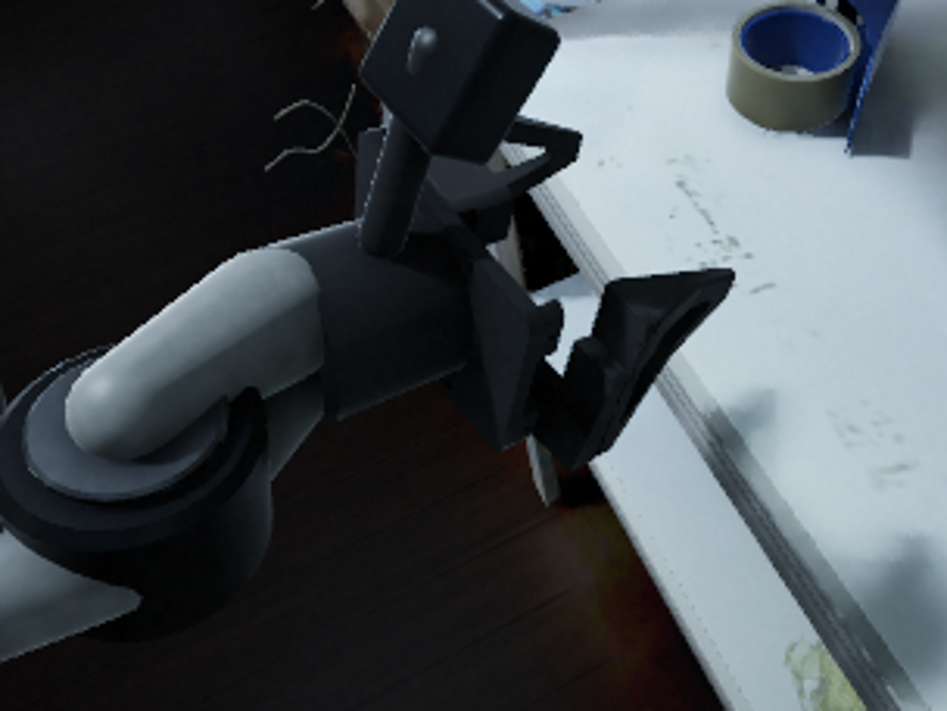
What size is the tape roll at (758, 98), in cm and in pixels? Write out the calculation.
Actual span: about 8.5 cm
Edges: (729, 50), (853, 81)
Apparent span = sqrt((853 - 729)^2 + (81 - 50)^2) = 128 px
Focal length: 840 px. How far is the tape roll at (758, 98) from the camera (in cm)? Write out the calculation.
Depth = focal length * actual span / apparent span = 840 * 8.5 / 128 = 55.8 cm
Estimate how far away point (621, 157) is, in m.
0.59
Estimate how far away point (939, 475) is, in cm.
43.7
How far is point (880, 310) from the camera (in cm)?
50.1
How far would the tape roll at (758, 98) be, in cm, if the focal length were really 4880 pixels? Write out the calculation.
Depth = focal length * actual span / apparent span = 4880 * 8.5 / 128 = 324.1 cm
